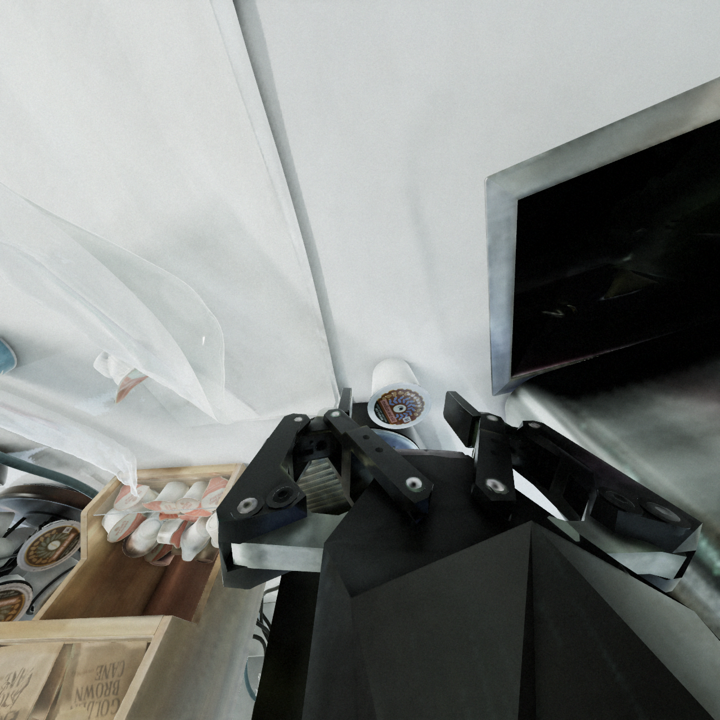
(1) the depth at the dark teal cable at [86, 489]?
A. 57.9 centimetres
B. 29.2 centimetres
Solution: B.
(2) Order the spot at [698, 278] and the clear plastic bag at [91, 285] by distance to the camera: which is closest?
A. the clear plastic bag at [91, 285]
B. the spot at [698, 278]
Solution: A.
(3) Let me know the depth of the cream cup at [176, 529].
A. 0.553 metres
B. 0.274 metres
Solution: B.
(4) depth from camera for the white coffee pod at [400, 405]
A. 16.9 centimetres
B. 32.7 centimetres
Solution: A.
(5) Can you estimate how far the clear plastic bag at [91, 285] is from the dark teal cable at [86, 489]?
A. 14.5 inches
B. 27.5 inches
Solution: A.
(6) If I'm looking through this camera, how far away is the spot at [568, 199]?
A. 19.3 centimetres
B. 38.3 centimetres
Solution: B.
